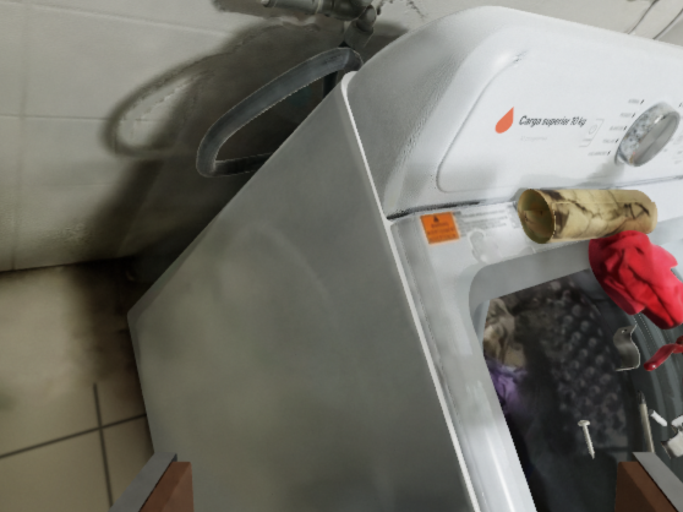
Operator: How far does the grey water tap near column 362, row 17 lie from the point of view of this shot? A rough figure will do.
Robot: Roughly 53 cm.
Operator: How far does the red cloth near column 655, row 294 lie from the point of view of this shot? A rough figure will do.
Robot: Roughly 51 cm.
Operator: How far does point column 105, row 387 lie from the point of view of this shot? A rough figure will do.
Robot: Roughly 114 cm.
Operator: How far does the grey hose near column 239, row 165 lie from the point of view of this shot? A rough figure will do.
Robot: Roughly 62 cm.
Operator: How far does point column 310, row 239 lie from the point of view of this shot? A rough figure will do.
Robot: Roughly 51 cm.
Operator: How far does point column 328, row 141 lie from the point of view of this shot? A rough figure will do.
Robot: Roughly 46 cm.
